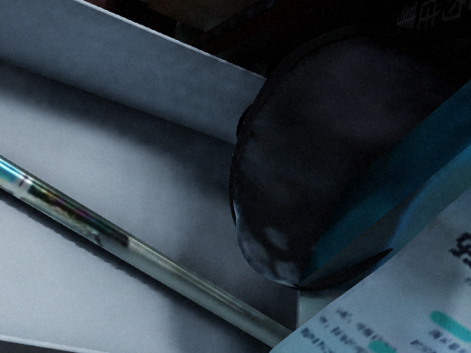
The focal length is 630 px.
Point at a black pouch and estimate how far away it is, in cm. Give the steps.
Position in the image: (372, 73)
Edge pixels: (272, 280), (389, 25)
Size in pixels = sqrt((389 - 272)**2 + (280 - 25)**2) = 281 px
True size ~ 9.2 cm
Distance = focal length * true size / size in pixels = 630 * 9.2 / 281 = 20.6 cm
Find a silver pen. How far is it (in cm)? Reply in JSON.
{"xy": [138, 253], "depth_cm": 23.1}
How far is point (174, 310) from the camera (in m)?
0.243
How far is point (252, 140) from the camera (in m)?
0.198
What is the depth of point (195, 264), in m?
0.254
